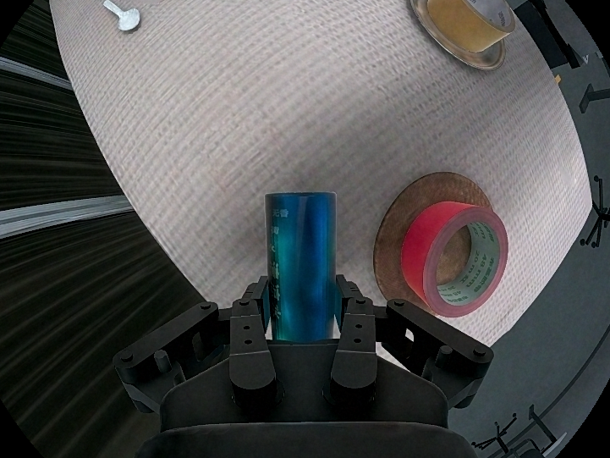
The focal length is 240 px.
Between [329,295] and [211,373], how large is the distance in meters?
0.078

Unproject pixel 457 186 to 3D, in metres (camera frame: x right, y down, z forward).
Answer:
(0.151, -0.041, 0.201)

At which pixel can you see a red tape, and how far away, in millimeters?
[417,254], 180 millimeters

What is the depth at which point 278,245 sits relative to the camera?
11.8 centimetres

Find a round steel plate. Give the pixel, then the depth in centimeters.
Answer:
(420, 3), 16.2 centimeters

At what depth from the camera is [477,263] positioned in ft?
0.657

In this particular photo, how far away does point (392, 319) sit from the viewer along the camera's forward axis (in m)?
0.100

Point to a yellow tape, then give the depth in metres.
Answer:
[471,20], 0.127 metres

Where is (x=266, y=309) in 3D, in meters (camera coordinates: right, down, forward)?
(-0.021, 0.044, 0.125)

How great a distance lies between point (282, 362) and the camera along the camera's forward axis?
69 mm

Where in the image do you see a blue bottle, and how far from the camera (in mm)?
[303,267], 117 mm

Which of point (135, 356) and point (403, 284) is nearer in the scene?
point (135, 356)

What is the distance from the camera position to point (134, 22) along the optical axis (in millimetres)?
158

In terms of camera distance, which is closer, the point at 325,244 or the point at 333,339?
the point at 333,339

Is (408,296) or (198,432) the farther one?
(408,296)

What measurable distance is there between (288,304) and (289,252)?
0.029 metres

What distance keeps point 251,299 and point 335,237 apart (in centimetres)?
5.4

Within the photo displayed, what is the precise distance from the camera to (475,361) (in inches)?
2.22

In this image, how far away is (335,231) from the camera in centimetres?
12.7

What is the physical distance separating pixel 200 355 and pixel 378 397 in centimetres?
8.1

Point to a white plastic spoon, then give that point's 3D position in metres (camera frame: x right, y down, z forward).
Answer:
(134, 19), at (-0.211, -0.260, 0.157)

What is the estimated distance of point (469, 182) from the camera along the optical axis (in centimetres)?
20.0
